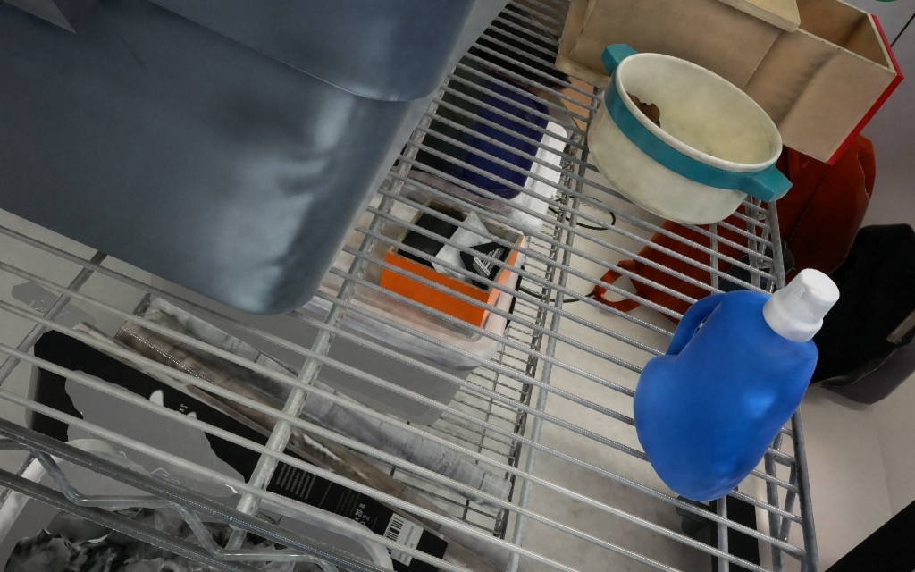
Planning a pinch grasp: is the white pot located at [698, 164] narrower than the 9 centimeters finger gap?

no

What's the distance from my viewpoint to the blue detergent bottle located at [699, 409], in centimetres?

Maybe 41.3 centimeters.

